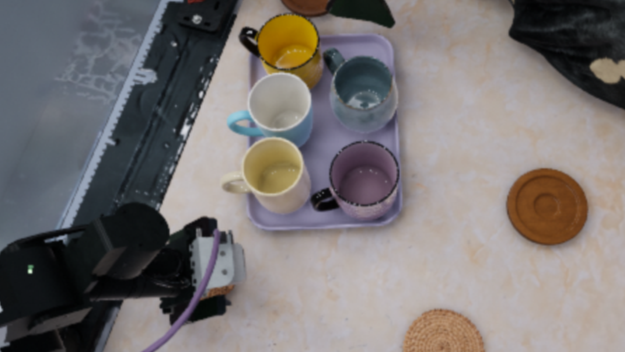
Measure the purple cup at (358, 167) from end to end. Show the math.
Physical size: about 10.5 cm
Endpoints: (349, 215), (364, 140)
Apparent size = sqrt((364 - 349)^2 + (215 - 140)^2) = 76 px
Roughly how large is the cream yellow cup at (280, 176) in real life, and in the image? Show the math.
Physical size: about 10.6 cm
Endpoints: (242, 159), (310, 189)
Apparent size = sqrt((310 - 242)^2 + (189 - 159)^2) = 74 px
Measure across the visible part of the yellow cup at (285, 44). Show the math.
Physical size: about 11.1 cm
Endpoints: (266, 21), (317, 81)
Apparent size = sqrt((317 - 266)^2 + (81 - 21)^2) = 79 px
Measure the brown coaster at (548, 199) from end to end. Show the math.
Physical size: about 11.4 cm
Endpoints: (505, 206), (588, 206)
Apparent size = 588 - 505 = 83 px
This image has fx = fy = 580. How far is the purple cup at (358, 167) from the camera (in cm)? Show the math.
Distance from the camera = focal length * physical size / apparent size = 580 * 10.5 / 76 = 80.1 cm
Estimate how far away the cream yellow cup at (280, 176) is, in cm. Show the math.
Distance from the camera = focal length * physical size / apparent size = 580 * 10.6 / 74 = 83.1 cm
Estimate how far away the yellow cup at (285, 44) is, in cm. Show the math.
Distance from the camera = focal length * physical size / apparent size = 580 * 11.1 / 79 = 81.5 cm
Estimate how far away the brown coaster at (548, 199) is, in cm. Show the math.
Distance from the camera = focal length * physical size / apparent size = 580 * 11.4 / 83 = 79.7 cm
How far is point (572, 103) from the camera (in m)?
0.858
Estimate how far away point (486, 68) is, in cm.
87.9
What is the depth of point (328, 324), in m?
0.790
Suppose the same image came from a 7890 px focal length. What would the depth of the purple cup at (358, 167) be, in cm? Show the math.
Distance from the camera = focal length * physical size / apparent size = 7890 * 10.5 / 76 = 1090.1 cm
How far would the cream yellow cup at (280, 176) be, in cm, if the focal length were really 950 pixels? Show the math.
Distance from the camera = focal length * physical size / apparent size = 950 * 10.6 / 74 = 136.1 cm
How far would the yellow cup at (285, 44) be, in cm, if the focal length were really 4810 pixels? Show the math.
Distance from the camera = focal length * physical size / apparent size = 4810 * 11.1 / 79 = 675.8 cm
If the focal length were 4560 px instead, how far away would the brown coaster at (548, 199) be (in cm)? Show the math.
Distance from the camera = focal length * physical size / apparent size = 4560 * 11.4 / 83 = 626.3 cm
